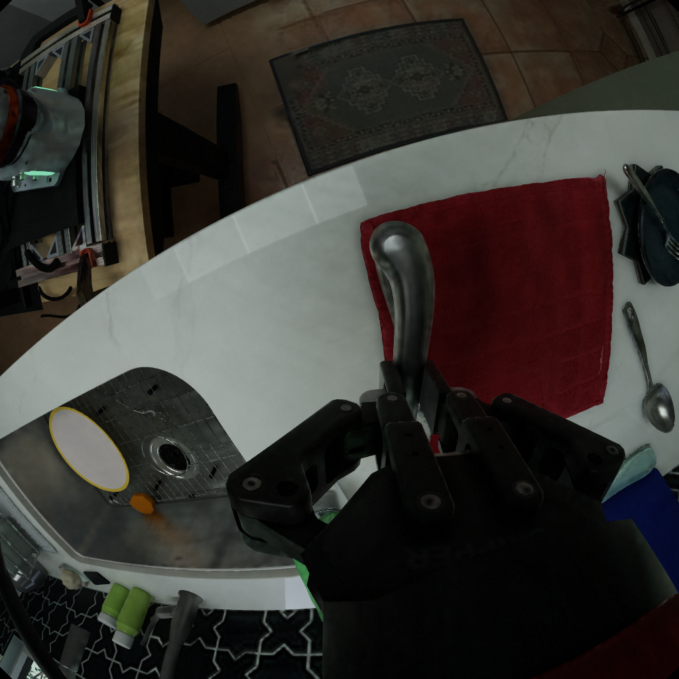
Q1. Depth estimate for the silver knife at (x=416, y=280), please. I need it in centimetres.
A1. Approximately 13.6 centimetres

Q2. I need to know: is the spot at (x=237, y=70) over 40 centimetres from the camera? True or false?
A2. True

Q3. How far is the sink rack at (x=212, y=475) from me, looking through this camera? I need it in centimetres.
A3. Approximately 63.4 centimetres

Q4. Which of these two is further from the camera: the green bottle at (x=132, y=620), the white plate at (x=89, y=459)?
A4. The white plate

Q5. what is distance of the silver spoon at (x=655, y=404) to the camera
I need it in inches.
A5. Approximately 12.1 inches

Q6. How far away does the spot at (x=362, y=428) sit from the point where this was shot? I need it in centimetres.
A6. Approximately 11.4 centimetres

